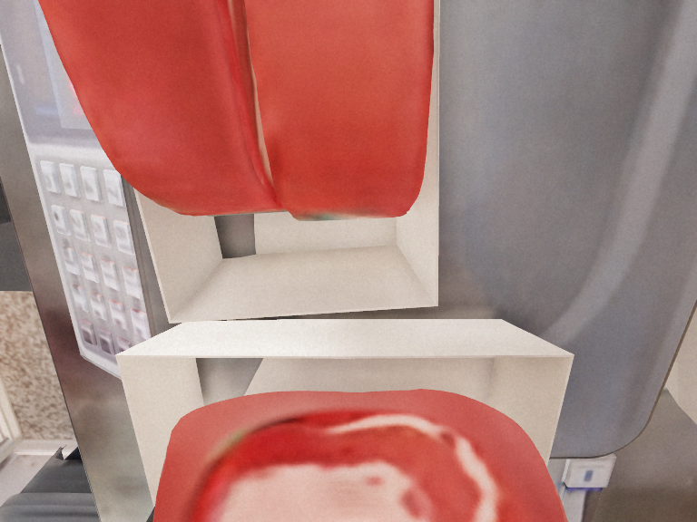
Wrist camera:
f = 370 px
What's the depth of the spot at pixel (x=558, y=2) in this frame?
about 0.118 m
What's the depth of the spot at pixel (x=648, y=24) in this frame?
about 0.121 m
What's the depth of the spot at pixel (x=592, y=510) in this frame?
about 0.338 m
What's the depth of the spot at pixel (x=391, y=154) in this frame?
about 0.067 m
What's the depth of the spot at pixel (x=254, y=329) in this frame?
about 0.142 m
What's the depth of the spot at pixel (x=94, y=101) in this frame?
about 0.064 m
